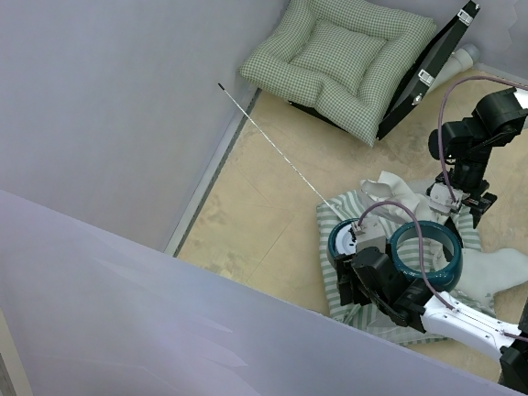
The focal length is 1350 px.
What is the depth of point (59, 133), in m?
2.023
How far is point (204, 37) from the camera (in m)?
2.587
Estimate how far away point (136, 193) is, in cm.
248.9
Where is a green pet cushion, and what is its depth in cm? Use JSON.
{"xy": [348, 40], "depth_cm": 294.0}
